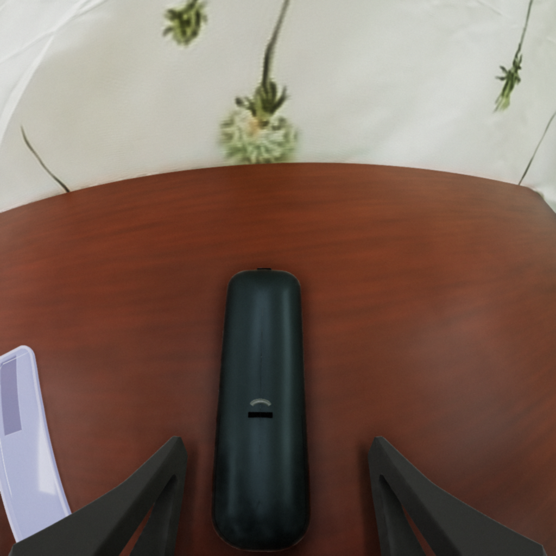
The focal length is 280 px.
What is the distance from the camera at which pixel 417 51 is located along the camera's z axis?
166 mm

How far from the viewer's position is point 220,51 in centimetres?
14.8

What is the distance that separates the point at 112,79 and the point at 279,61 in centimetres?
13.4

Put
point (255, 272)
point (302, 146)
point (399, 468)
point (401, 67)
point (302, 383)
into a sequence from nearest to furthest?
point (399, 468) → point (302, 383) → point (255, 272) → point (401, 67) → point (302, 146)

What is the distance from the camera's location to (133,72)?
0.484 ft

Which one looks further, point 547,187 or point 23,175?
point 547,187

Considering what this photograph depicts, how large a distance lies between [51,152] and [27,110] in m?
0.054

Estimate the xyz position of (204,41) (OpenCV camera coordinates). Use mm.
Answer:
(-51, -163, 136)

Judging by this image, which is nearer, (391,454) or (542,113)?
(391,454)

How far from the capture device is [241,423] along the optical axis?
0.104m

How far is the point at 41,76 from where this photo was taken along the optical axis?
0.122 meters

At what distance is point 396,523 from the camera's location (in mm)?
63

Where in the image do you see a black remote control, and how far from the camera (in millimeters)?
(252, 491), 83 millimeters

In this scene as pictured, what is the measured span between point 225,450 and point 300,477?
3.3 centimetres

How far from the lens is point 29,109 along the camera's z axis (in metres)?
0.139

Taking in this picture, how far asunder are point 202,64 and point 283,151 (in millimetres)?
124

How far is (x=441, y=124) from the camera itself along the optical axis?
0.746ft

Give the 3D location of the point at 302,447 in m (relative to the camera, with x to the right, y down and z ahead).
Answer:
(0.010, 0.072, 0.101)
